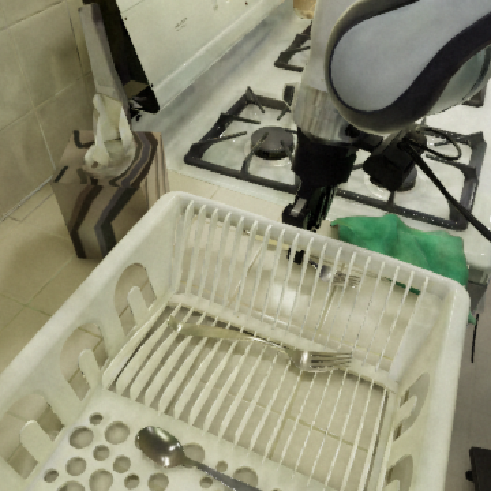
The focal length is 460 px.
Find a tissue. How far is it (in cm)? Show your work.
Position in the image: (109, 128)
Edges: (93, 129), (130, 130)
Apparent size = √((130 − 93)² + (130 − 129)²) = 37 px
Real size ≈ 4.2 cm
Distance = focal length × real size / apparent size = 460 × 4.2 / 37 = 52.2 cm
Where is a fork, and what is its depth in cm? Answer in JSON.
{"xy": [298, 360], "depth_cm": 49.4}
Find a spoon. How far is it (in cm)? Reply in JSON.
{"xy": [156, 446], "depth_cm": 42.6}
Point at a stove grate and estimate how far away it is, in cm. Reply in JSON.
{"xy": [243, 175], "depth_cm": 75.6}
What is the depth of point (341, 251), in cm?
49.1
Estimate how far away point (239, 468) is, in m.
0.427
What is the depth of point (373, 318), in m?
0.562
